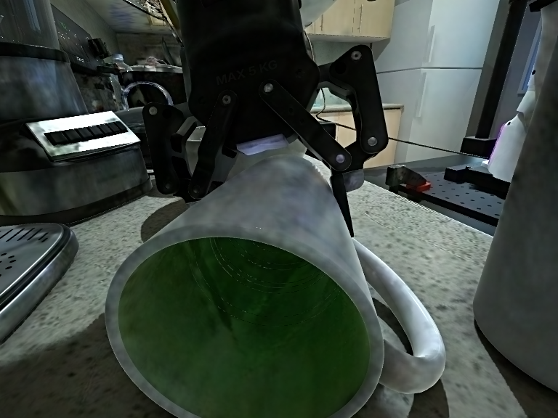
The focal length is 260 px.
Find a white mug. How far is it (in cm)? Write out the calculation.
Pixel: (306, 321)
Edges: (164, 408), (370, 251)
Apparent size = √((370 − 164)² + (408 − 251)²) = 259 px
Actual size ≈ 12.7 cm
Distance from the camera = focal length × actual size / apparent size = 260 × 12.7 / 259 = 12.7 cm
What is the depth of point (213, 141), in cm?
15.5
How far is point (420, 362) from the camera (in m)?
0.094
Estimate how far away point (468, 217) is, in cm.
40.0
